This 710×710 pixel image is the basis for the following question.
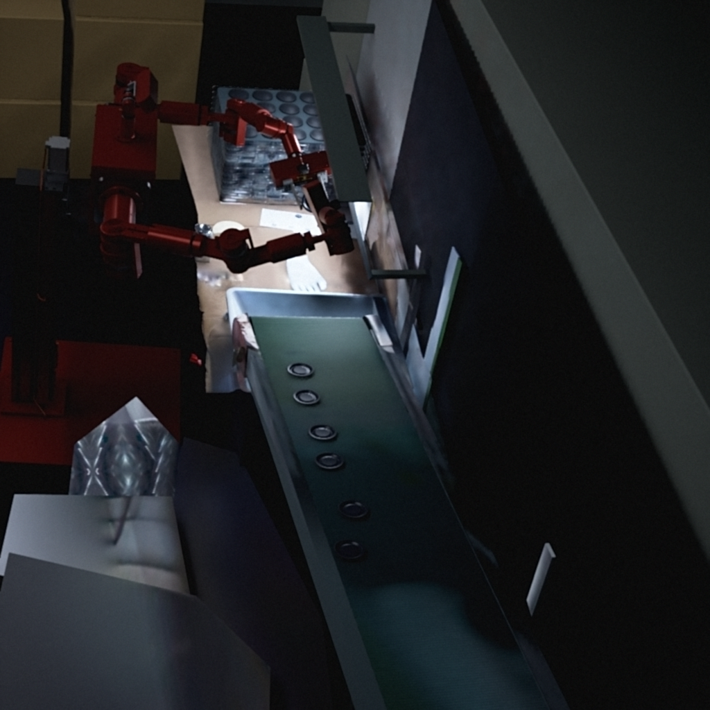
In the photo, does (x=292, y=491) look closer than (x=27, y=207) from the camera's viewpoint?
Yes

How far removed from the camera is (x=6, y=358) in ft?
15.601

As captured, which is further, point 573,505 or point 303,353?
point 303,353

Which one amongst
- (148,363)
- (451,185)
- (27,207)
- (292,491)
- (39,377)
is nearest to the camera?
(292,491)

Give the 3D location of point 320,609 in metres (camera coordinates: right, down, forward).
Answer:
(-0.103, 0.766, 4.518)

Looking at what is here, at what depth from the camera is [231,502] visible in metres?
3.953

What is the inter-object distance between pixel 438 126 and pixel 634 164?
0.752 meters

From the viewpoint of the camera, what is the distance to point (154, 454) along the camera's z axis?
13.345ft

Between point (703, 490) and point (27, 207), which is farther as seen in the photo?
point (27, 207)

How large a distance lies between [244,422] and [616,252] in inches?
50.59

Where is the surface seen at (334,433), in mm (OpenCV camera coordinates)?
(-49, 188, 3576)

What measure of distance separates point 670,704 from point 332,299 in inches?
81.20

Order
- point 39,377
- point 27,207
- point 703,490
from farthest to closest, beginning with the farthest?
point 39,377
point 27,207
point 703,490

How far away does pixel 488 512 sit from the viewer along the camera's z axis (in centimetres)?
346.3

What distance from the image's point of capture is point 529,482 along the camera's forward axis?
3186mm

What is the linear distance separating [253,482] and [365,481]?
660 mm

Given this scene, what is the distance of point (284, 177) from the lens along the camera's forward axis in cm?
411.4

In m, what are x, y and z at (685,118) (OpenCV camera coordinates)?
(0.790, -0.566, 3.587)

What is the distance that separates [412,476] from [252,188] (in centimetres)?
157.2

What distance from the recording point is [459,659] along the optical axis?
9.648 feet

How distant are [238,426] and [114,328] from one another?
1.405 meters

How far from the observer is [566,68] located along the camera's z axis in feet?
12.067

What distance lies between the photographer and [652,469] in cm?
299.2
